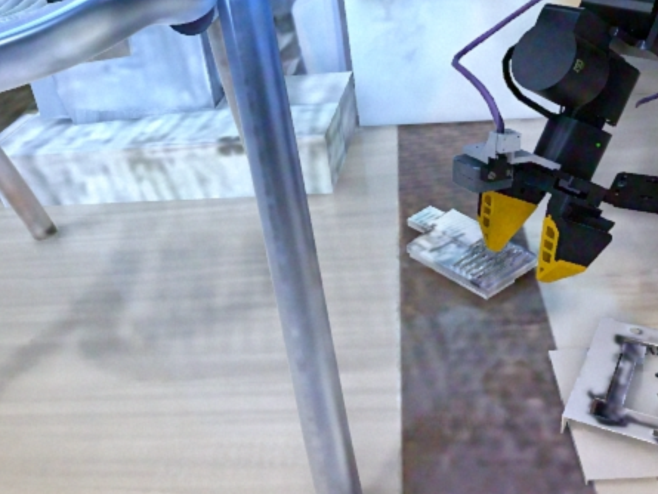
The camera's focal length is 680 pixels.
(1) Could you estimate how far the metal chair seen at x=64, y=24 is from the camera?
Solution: 358 mm.
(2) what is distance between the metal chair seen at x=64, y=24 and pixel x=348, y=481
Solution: 368 mm.
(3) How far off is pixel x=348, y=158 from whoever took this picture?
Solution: 1081 mm.
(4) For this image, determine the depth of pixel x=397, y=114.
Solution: 1145 mm.
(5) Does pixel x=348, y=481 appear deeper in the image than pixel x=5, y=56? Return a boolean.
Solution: True
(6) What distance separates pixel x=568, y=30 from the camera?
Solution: 531 mm.
